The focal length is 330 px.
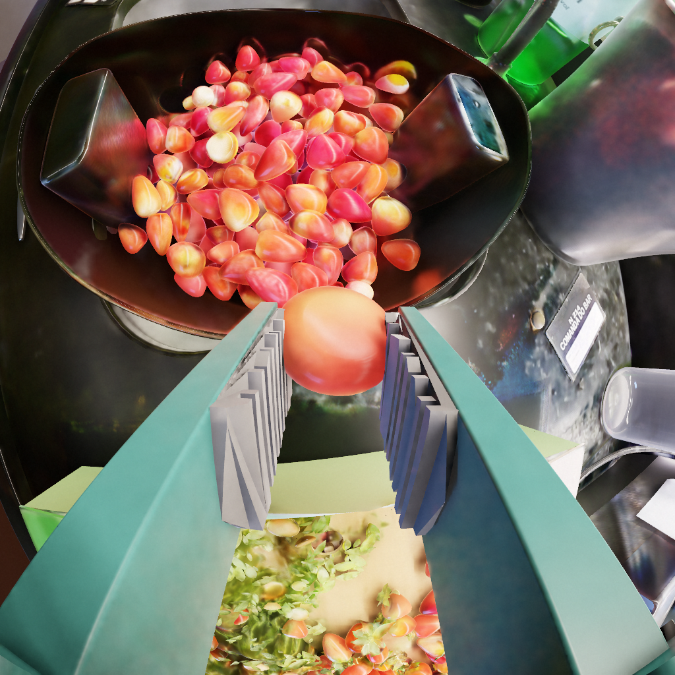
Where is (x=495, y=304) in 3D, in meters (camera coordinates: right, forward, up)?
(0.123, 0.236, 0.026)

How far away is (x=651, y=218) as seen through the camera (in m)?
0.136

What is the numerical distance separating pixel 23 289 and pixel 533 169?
0.398 m

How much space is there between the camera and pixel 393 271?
0.275 m

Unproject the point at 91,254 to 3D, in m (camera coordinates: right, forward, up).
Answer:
(-0.147, 0.156, 0.050)

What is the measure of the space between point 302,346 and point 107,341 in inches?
7.07

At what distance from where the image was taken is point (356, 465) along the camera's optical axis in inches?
7.23

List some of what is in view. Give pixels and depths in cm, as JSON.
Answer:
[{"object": "dark grey card", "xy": [573, 323], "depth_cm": 25.5}, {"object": "red strawberry", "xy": [354, 356], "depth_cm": 6.5}, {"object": "berry", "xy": [358, 213], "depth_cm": 20.9}]

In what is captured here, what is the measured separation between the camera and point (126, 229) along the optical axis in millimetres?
177

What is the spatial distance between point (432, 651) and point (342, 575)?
5.66 inches

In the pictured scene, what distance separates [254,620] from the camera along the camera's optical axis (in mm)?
169

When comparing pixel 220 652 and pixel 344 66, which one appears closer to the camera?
pixel 220 652

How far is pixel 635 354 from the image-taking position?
28.0cm

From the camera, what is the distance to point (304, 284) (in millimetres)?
187

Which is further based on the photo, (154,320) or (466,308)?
(466,308)

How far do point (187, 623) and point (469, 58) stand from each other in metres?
0.282

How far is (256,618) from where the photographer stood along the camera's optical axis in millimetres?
165

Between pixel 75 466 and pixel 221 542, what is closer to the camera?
pixel 221 542
